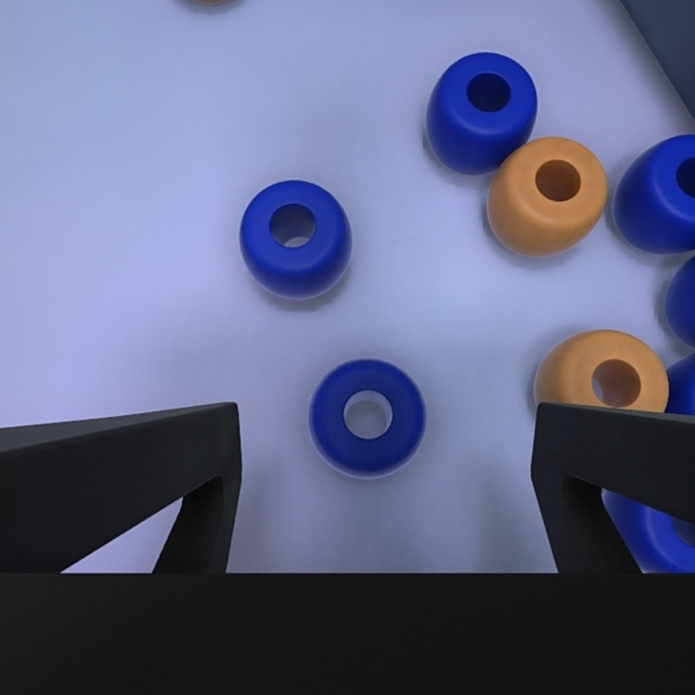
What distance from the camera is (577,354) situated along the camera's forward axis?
13.3 cm

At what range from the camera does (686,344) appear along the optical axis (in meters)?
0.152

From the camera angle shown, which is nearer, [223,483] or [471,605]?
[471,605]

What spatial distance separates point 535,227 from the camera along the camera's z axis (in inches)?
5.57

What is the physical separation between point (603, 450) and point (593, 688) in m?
0.062

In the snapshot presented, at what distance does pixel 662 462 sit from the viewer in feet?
0.201

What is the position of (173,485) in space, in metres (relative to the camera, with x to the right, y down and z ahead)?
(-0.019, 0.015, 0.066)

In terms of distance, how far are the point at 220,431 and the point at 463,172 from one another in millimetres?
107

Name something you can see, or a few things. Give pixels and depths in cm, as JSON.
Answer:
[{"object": "blue bead", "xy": [340, 384], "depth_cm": 13.2}, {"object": "orange bead", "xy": [523, 208], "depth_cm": 14.1}]

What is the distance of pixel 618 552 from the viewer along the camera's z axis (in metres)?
0.081

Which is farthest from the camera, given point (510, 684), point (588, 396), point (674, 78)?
point (674, 78)

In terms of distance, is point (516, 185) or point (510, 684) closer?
point (510, 684)

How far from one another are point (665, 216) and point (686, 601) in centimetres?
14.4

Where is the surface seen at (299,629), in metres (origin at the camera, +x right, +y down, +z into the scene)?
(-0.001, 0.009, 0.018)

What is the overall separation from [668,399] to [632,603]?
0.445 ft

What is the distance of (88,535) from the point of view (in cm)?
4.7

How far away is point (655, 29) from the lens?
16.3 centimetres

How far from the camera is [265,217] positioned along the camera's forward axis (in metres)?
0.140
